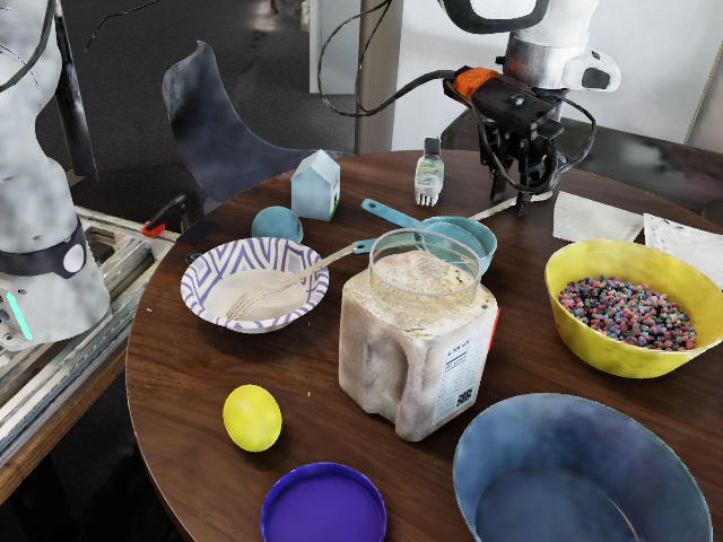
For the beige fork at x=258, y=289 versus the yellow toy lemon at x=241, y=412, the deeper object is the beige fork.
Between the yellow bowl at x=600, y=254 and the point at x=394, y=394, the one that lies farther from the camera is the yellow bowl at x=600, y=254.
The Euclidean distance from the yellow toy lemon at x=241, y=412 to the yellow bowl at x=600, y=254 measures 42.4 cm.
